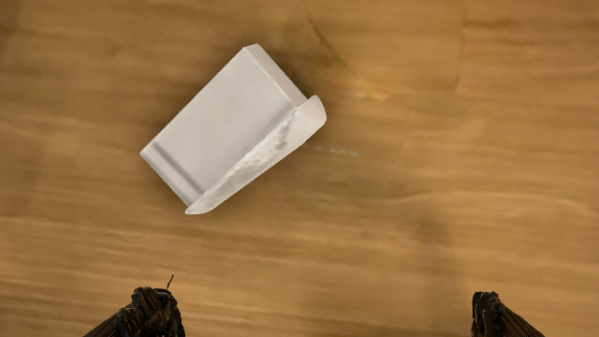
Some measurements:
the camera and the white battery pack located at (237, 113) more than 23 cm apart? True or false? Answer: false
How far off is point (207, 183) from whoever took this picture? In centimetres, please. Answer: 17.4
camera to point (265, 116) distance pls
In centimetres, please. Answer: 16.3
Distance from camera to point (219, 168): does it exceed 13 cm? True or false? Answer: true
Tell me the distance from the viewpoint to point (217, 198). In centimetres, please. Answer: 17.5
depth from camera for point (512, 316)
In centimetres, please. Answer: 8.4
